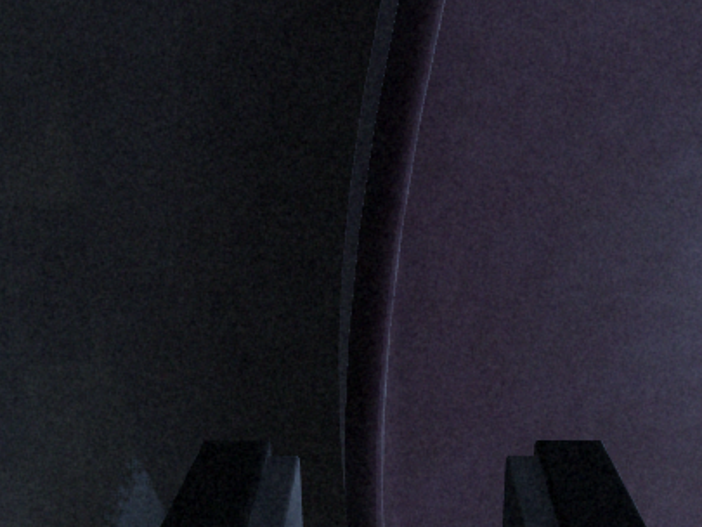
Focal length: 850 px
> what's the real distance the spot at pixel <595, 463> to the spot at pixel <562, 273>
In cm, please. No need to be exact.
7
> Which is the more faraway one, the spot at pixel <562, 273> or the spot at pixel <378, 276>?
spot at pixel <562, 273>
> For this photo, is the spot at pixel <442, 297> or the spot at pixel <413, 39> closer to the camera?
spot at pixel <413, 39>
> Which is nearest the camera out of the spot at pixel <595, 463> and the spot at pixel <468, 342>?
spot at pixel <595, 463>
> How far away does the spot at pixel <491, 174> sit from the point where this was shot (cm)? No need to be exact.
12
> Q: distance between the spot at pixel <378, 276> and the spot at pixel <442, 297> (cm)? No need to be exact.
4
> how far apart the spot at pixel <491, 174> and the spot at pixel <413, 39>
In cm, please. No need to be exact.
5
